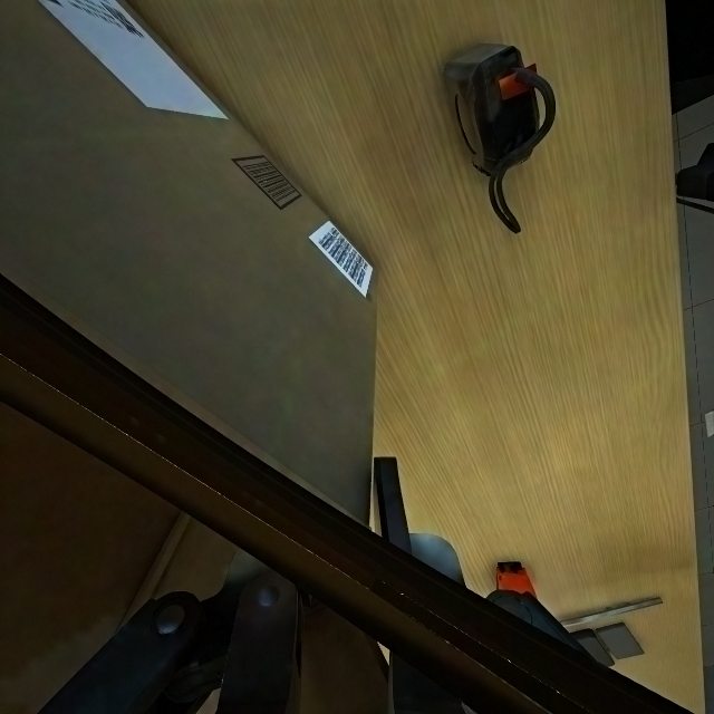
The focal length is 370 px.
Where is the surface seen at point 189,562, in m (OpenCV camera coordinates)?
(-0.090, 0.111, 0.202)

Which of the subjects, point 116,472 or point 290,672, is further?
point 116,472

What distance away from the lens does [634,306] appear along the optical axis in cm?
33.7

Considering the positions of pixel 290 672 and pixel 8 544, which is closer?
pixel 290 672

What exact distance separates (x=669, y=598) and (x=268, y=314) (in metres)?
0.741

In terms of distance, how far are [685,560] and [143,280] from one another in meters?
0.710

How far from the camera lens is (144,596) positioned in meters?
0.214

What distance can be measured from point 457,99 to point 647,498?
19.24 inches

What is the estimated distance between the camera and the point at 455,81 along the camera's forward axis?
9.13 inches

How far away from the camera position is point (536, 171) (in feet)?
0.946

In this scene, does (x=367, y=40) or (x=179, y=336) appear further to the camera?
(x=367, y=40)

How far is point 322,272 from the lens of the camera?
0.682ft

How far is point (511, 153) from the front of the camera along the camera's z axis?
0.732ft

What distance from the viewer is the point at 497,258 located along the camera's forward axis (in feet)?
1.054

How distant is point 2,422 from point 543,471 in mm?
493

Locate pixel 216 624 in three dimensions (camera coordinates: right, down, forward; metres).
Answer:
(-0.030, 0.058, 0.081)

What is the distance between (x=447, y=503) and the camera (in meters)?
0.470

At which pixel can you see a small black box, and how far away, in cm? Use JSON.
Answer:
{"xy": [499, 141], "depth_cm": 22.2}
